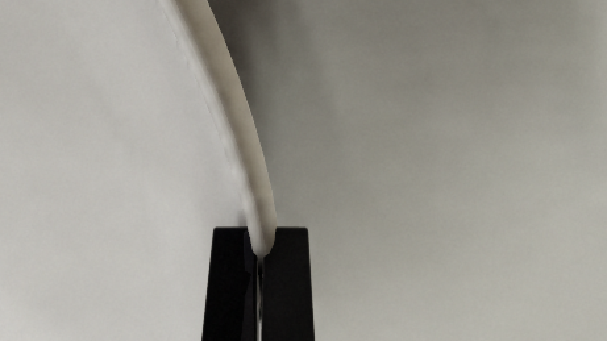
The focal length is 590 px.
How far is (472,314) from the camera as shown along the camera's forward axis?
0.563 feet

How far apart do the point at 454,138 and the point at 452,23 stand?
0.028m

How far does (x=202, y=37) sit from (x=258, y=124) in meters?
0.082

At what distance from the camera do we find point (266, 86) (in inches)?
5.74

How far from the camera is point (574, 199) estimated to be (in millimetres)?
143

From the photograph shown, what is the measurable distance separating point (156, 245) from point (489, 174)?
80 mm

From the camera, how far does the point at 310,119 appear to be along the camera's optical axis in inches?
5.83

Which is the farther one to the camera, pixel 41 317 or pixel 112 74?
pixel 41 317

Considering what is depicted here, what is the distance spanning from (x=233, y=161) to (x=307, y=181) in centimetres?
8.2

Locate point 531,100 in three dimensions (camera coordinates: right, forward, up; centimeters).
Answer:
(4.9, 13.2, 1.5)

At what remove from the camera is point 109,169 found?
0.106m

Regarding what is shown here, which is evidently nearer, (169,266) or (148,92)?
(148,92)

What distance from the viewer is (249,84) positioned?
147 mm

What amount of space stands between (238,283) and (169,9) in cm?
3.8

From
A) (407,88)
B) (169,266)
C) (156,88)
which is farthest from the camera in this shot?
(407,88)

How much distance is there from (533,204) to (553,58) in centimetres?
3.8

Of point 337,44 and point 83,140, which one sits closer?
point 83,140

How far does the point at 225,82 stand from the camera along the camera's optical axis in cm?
7.5

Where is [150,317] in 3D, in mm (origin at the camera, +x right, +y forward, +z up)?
(-34, 130, -33)

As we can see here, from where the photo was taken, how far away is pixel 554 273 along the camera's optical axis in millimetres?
156

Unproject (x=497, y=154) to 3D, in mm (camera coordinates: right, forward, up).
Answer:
(45, 141, 4)

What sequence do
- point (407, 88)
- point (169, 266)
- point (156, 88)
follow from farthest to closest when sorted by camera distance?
point (407, 88) → point (169, 266) → point (156, 88)

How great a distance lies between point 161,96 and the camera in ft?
0.296
